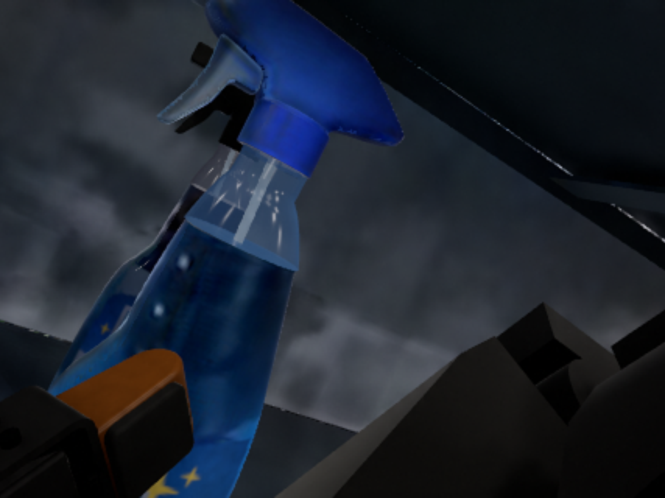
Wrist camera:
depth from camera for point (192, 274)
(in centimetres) 17.6 centimetres.
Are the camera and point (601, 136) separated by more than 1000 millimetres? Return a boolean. False
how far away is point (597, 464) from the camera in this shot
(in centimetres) 1.7 centimetres.
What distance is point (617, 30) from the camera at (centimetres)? 28.9 centimetres.
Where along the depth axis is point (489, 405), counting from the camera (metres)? 0.027 metres.
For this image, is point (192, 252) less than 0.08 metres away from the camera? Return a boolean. False
